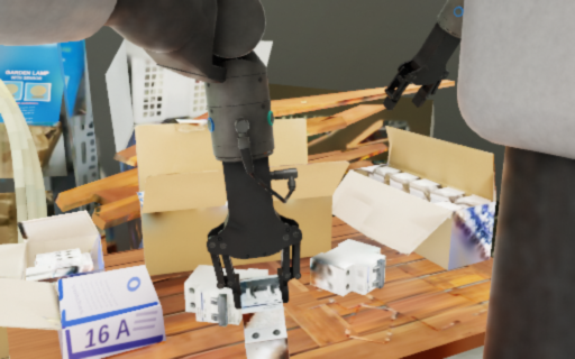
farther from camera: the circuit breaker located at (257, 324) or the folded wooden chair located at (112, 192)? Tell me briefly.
Looks like the folded wooden chair.
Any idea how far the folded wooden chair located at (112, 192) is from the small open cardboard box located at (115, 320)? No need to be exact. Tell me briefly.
It comes to 22 in.
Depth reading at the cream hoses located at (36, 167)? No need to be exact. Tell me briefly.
43 in from the camera.
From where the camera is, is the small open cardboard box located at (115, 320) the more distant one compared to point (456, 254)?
no
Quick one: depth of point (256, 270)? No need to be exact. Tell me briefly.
That's 27 in.
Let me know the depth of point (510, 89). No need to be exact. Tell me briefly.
About 14 in.
